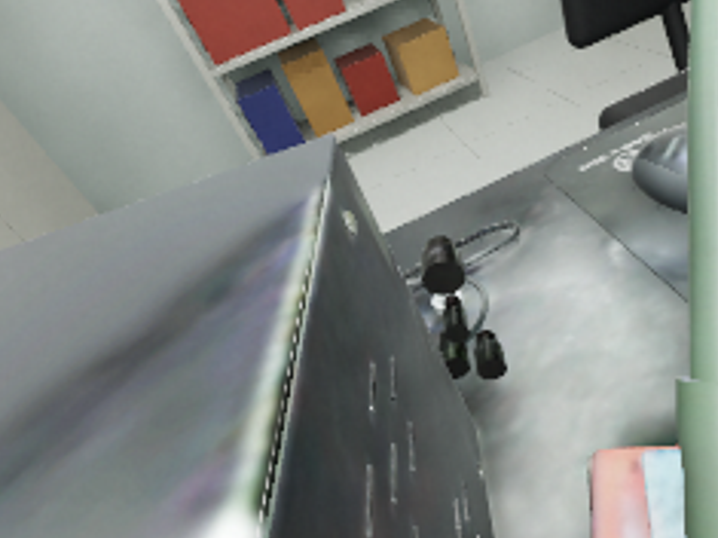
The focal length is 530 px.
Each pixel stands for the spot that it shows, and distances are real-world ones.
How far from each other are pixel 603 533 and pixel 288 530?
4.89 inches

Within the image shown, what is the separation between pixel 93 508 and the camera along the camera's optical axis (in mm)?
81

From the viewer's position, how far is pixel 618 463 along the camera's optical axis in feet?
0.53

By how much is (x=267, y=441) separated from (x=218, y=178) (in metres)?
0.10

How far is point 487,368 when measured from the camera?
21.6cm

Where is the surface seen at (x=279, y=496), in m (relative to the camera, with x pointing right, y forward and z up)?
(-0.009, 0.071, -0.029)

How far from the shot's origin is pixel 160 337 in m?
0.11

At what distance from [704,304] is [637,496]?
0.12 m

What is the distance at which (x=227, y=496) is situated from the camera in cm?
7.1

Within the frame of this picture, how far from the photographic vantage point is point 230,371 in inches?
3.59

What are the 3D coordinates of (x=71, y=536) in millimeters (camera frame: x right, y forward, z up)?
(-36, 78, -35)

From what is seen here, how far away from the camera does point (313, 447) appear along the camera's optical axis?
8.3 cm

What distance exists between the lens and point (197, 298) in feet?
0.38

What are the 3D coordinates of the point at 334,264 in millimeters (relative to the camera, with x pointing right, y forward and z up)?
(-3, 119, 1)

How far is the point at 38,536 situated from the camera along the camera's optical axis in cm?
8.1
